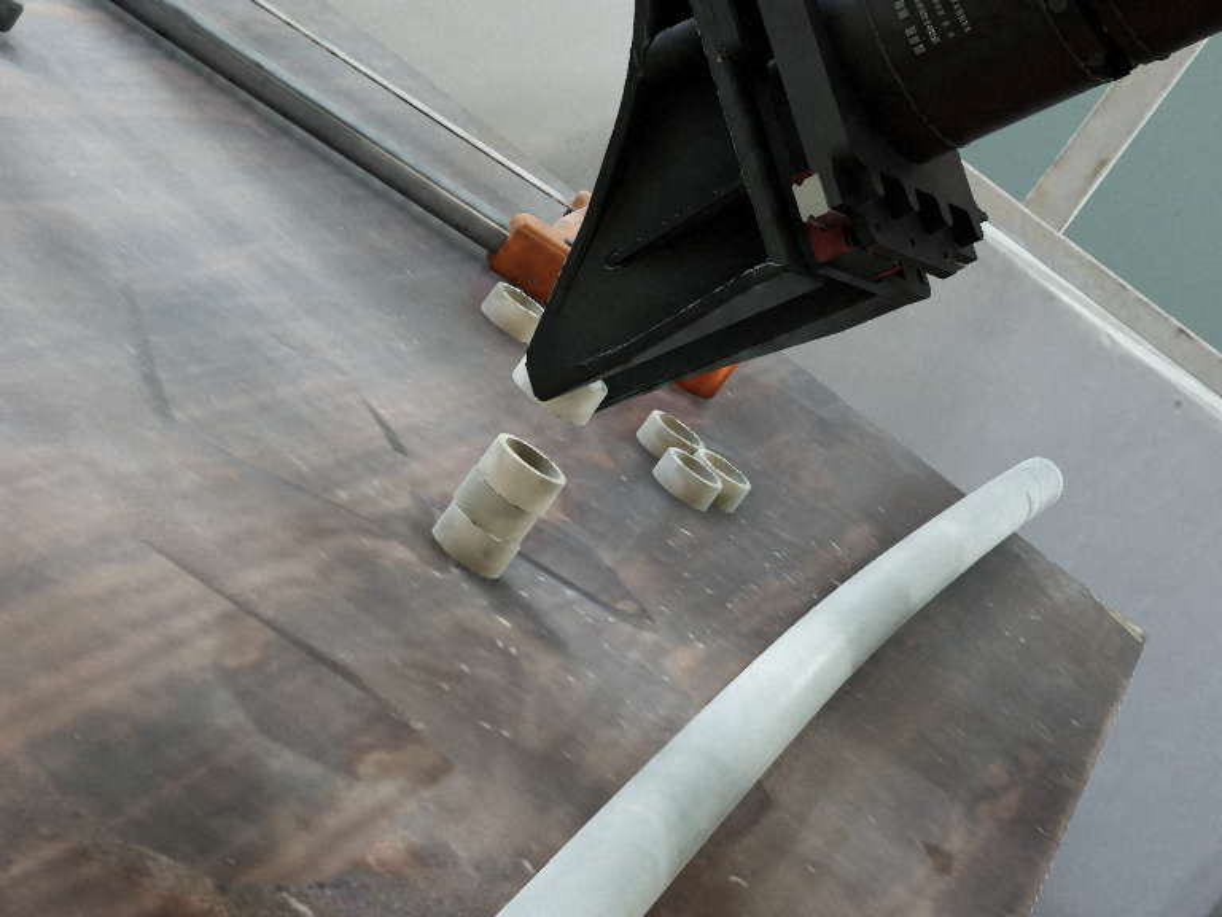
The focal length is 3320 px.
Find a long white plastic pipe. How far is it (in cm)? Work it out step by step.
Position in the image: (813, 650)
Opposite edges: (747, 665), (806, 724)
Size in the image = √((806 - 747)² + (724 - 665)²) = 83 px
Physical size ≈ 2.2 cm
Distance from the camera = focal length × physical size / size in the image = 3320 × 2.2 / 83 = 88.0 cm
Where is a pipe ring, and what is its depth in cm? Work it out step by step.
Position in the image: (677, 470)
Opposite edges: (660, 458), (714, 499)
Size in the image = √((714 - 660)² + (499 - 458)²) = 68 px
Physical size ≈ 2.1 cm
Distance from the camera = focal length × physical size / size in the image = 3320 × 2.1 / 68 = 102.5 cm
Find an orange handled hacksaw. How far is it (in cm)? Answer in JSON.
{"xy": [537, 269], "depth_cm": 116.2}
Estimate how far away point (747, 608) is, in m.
0.991
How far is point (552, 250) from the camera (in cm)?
116.0
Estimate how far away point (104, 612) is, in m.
0.674
